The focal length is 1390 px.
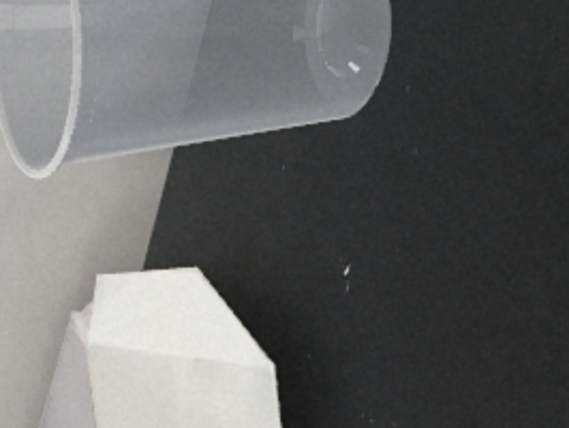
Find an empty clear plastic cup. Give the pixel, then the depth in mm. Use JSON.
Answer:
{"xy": [270, 18], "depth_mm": 423}

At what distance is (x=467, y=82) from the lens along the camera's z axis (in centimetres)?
41.8

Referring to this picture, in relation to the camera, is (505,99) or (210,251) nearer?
(505,99)

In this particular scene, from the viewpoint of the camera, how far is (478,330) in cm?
42.0

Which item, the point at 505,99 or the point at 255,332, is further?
the point at 255,332

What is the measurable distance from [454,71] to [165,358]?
0.662 feet

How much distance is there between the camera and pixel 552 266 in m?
0.389

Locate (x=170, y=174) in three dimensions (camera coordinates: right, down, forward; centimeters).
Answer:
(-5.0, -1.7, 61.0)

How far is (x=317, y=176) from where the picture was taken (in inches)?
19.59

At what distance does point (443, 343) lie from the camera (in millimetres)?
436

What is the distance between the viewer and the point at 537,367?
1.302 ft

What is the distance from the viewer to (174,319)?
1.829ft

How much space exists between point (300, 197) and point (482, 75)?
115mm

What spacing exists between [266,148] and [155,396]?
0.122 m

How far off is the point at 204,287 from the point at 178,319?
0.028 metres

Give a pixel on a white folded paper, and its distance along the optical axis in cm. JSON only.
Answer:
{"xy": [217, 416], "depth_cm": 53.5}

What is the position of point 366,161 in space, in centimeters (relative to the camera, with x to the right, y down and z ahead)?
(2.7, -1.7, 46.9)

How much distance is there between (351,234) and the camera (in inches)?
18.88
